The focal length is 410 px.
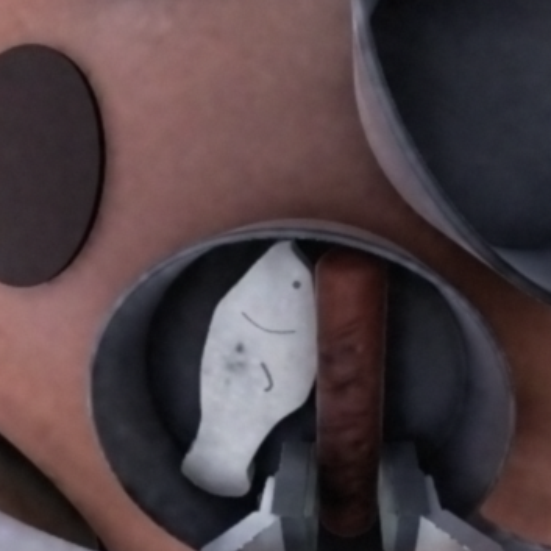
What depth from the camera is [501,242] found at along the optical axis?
0.114 m

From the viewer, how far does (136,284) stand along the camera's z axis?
0.096 m

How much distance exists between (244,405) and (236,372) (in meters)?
0.012

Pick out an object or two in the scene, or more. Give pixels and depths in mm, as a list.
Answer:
- brown sausage (345, 323): 100 mm
- white fish (269, 312): 117 mm

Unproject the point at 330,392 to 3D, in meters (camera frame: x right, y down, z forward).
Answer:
(0.014, 0.032, 0.107)

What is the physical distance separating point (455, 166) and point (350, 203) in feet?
0.115

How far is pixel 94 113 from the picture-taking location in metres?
0.128

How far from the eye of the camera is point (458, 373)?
4.97 inches

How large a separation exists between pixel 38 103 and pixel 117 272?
73 mm

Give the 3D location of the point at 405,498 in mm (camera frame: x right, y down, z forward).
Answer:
(32, 62, 96)

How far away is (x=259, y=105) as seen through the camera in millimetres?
122

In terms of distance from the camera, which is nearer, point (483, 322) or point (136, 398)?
point (483, 322)

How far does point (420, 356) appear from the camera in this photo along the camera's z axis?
12.7cm

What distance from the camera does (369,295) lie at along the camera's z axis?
0.098 meters

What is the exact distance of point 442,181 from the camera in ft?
0.369

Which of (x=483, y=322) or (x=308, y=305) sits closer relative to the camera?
(x=483, y=322)

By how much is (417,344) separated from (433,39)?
0.098 m

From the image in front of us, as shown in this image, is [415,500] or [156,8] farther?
[156,8]
